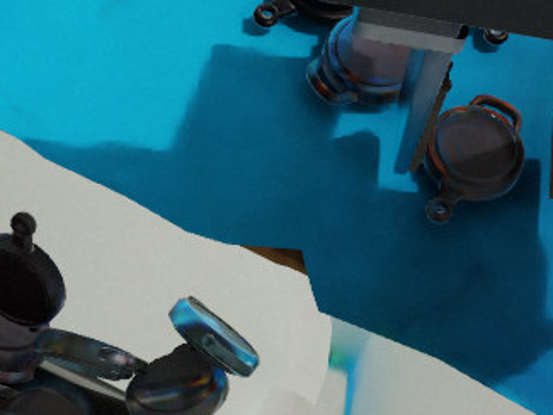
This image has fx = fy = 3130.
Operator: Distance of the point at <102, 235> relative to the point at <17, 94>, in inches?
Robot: 2.1 inches
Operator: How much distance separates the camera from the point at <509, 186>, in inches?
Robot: 30.9 inches
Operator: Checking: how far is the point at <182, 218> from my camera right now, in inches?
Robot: 30.3 inches
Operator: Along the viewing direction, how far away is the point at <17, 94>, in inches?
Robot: 30.7 inches
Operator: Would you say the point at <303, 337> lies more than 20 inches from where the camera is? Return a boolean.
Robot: true
